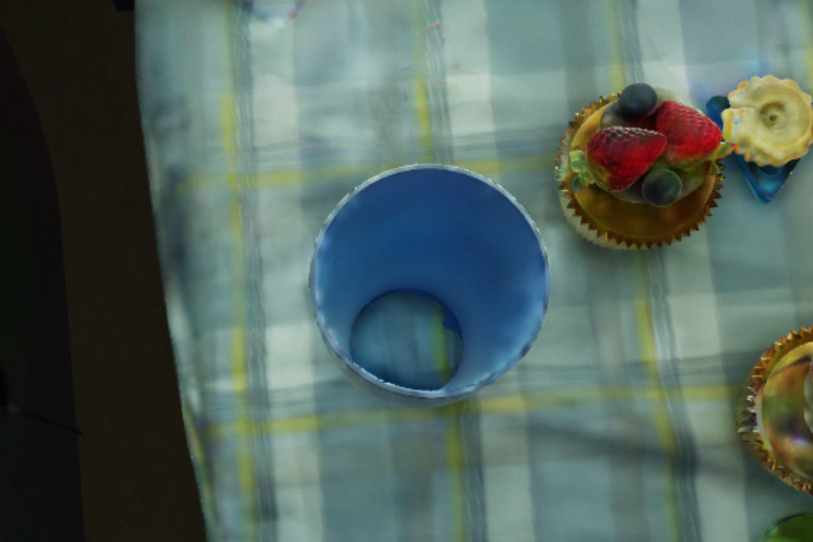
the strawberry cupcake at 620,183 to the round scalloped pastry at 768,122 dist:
0.105 metres
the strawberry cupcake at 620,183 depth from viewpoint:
0.324 metres
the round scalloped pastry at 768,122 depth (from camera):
0.377 metres
